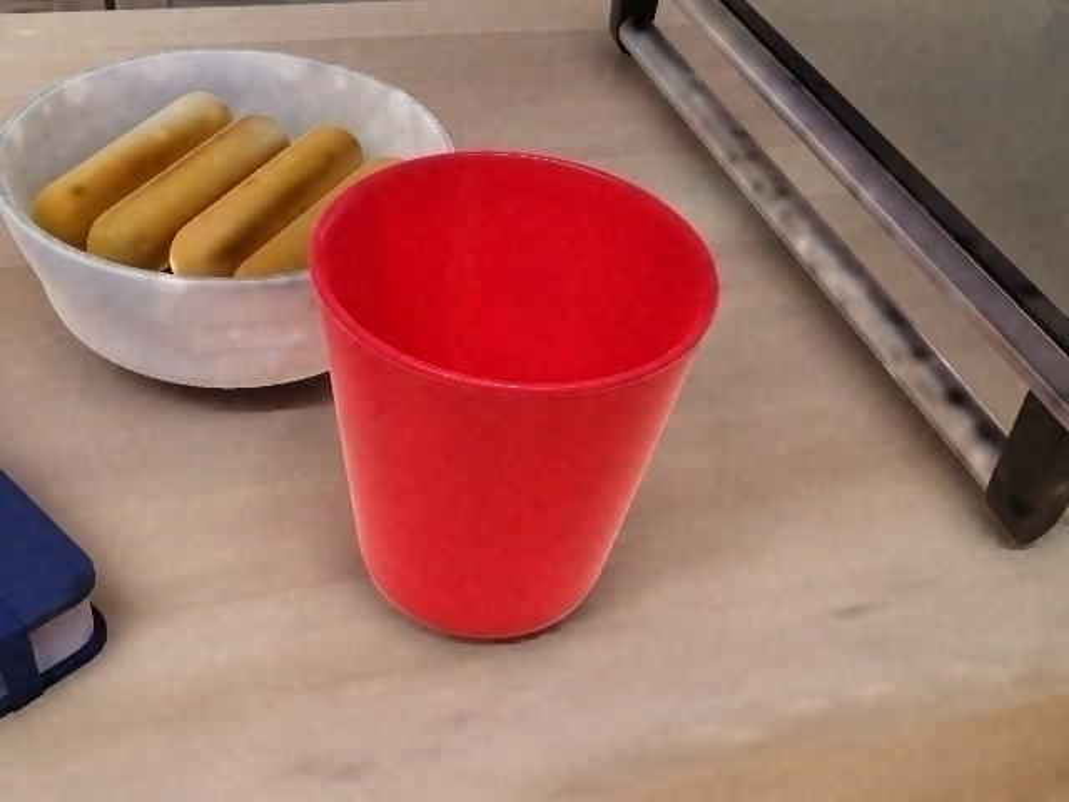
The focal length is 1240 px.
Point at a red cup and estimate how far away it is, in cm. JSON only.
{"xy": [481, 478], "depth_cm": 22.1}
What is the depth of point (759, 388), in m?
0.342
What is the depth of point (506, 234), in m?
0.268
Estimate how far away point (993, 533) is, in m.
0.309
